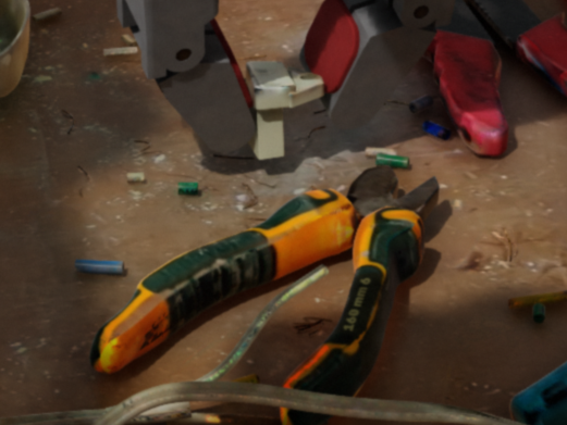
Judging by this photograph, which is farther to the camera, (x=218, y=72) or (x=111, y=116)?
(x=111, y=116)

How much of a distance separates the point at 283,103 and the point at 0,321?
0.141m

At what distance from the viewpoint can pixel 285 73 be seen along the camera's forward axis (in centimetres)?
123.3

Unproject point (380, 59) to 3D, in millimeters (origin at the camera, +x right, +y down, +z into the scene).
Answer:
(35, -56, 1223)

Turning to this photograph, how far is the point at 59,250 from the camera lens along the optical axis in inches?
47.04

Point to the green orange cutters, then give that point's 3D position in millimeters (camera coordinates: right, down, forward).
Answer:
(179, 294), at (-36, 28, 1137)

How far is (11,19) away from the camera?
4.324 feet

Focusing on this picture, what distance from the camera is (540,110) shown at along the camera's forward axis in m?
1.286

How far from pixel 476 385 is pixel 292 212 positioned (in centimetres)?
9.9

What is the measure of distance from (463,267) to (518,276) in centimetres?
2.0

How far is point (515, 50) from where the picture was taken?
1.328 meters

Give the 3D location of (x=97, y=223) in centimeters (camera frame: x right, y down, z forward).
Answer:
(-6.7, 0.4, 121.1)

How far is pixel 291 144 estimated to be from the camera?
1262 millimetres

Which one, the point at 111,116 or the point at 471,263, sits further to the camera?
the point at 111,116

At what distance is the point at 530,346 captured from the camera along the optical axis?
45.00 inches

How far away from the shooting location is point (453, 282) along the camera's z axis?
117.8 centimetres

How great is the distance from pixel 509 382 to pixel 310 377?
0.078 m
